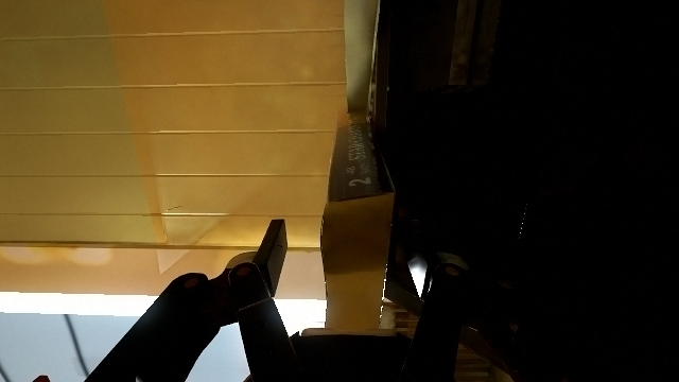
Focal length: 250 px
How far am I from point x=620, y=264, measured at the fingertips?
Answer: 24.7 cm
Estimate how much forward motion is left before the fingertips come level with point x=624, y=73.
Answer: 13.9 cm
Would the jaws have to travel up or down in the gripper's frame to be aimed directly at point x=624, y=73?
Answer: up
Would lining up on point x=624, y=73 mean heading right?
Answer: yes
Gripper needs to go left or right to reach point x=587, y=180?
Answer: right
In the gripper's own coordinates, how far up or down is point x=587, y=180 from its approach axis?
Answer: 2.5 cm down
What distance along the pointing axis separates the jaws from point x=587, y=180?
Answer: 12.7 cm
